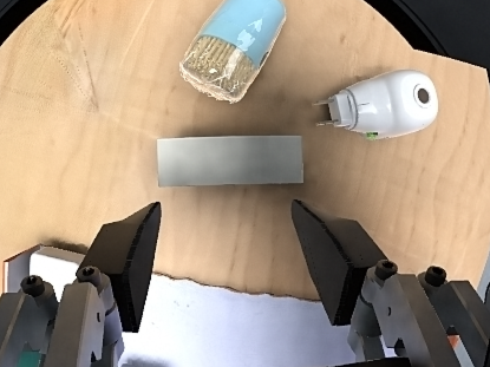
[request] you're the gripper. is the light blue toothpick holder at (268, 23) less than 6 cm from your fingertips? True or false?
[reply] False.
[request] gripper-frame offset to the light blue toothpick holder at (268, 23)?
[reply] Right by 2.7 cm; up by 8.2 cm; forward by 7.0 cm.
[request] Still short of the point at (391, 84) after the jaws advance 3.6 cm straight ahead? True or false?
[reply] True.
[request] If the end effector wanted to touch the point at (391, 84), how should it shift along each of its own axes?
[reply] Right by 9.4 cm; up by 5.4 cm; forward by 4.7 cm.
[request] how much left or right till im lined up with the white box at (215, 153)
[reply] Left by 0.4 cm.
